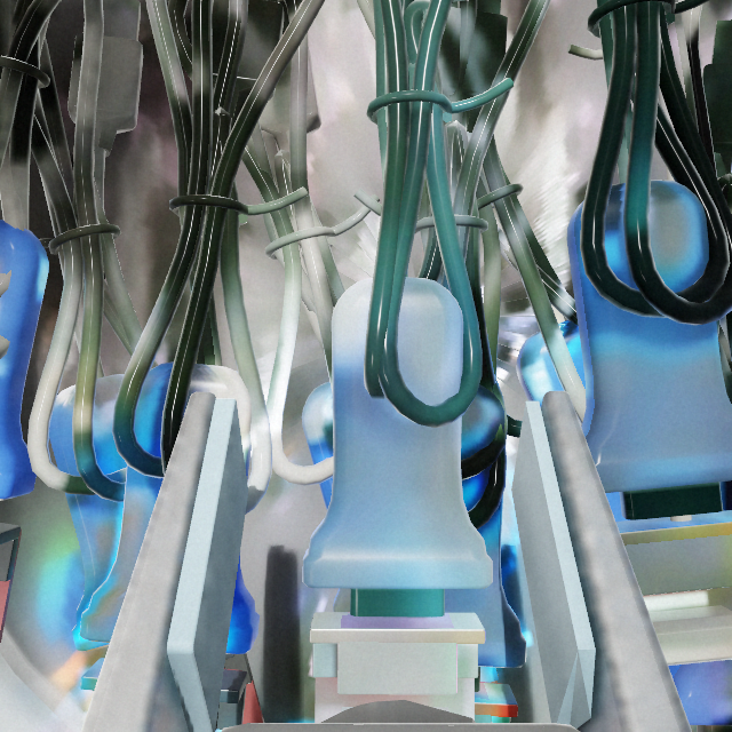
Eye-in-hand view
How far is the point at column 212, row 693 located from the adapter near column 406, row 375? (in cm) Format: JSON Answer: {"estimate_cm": 6.4}
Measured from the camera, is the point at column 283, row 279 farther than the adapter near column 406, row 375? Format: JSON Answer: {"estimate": true}
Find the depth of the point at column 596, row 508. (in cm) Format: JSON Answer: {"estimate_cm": 11.2}
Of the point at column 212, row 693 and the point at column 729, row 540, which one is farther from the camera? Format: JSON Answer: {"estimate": "point at column 729, row 540"}
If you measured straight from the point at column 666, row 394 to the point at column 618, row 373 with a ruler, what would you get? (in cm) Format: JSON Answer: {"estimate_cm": 0.9}
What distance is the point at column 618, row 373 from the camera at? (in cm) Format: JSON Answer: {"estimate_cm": 15.1}
